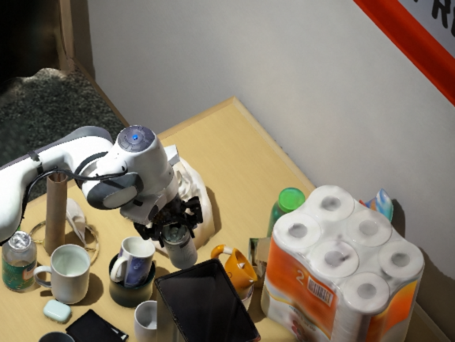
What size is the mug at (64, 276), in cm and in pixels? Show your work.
True span ≈ 12.4 cm
Opposite edges: (51, 290), (88, 253)
Span in the image = √((88 − 51)² + (290 − 253)²) = 52 px
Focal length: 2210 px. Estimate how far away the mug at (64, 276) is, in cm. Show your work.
Distance = focal length × true span / span in the image = 2210 × 12.4 / 52 = 527.0 cm
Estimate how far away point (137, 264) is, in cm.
492.2
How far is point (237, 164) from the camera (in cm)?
527.3
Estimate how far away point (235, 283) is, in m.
4.919
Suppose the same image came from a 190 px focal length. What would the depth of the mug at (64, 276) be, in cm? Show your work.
Distance = focal length × true span / span in the image = 190 × 12.4 / 52 = 45.3 cm
